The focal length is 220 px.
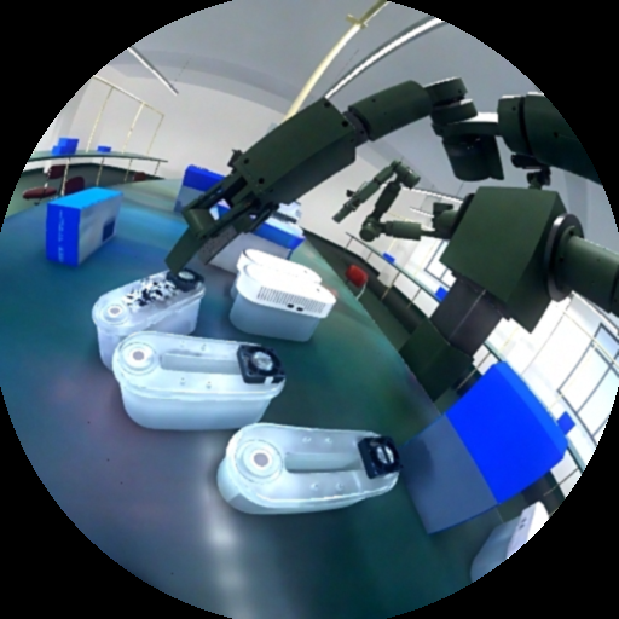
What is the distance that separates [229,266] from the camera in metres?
0.466

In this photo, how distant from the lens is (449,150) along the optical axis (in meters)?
0.160

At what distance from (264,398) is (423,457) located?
20.9 centimetres

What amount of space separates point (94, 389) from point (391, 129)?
371 mm

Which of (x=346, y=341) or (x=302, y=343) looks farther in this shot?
(x=346, y=341)

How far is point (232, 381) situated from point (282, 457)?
0.074m

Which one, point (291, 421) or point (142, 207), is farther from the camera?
point (142, 207)

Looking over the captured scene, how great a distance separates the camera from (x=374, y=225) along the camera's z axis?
34.23 inches

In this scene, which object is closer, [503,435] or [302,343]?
[503,435]

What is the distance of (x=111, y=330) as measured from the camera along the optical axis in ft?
0.443

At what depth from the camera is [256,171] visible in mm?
144

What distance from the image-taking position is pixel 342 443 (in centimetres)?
16.4

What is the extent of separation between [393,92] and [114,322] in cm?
32.1

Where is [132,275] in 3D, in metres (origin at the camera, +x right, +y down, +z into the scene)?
(-0.302, -0.059, 0.286)

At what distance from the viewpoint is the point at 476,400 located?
0.565 ft

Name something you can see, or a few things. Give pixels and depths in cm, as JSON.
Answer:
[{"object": "folding carton", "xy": [73, 238], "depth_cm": 18.7}]

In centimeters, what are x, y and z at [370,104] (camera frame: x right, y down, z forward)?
(5.3, -17.6, 12.5)

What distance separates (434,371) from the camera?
47.1cm
